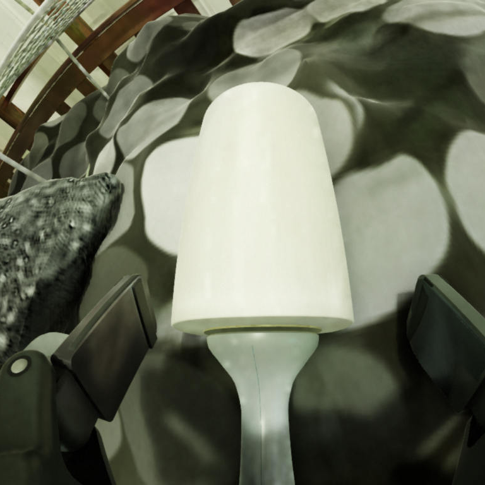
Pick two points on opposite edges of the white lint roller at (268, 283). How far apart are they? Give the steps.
Real size ≈ 5.2 cm
Opposite edges: (174, 283), (349, 283)
Size in pixels = 349 − 174 = 175 px
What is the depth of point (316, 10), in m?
0.194
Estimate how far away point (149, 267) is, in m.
0.143
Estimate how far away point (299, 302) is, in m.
0.061
